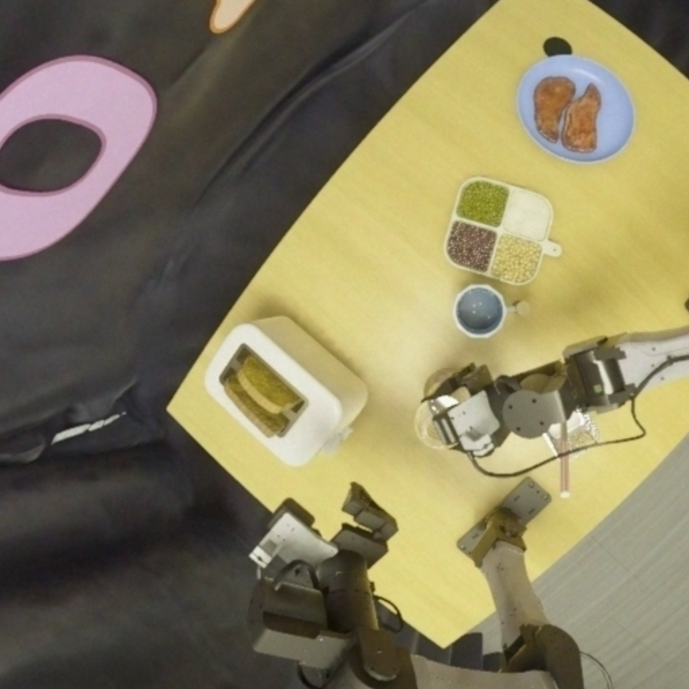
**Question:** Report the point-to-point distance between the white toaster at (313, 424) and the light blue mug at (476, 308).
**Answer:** 13.3 in

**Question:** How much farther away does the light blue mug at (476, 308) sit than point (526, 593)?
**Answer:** 9.2 in

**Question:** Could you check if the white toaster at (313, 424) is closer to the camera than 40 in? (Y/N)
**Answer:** Y

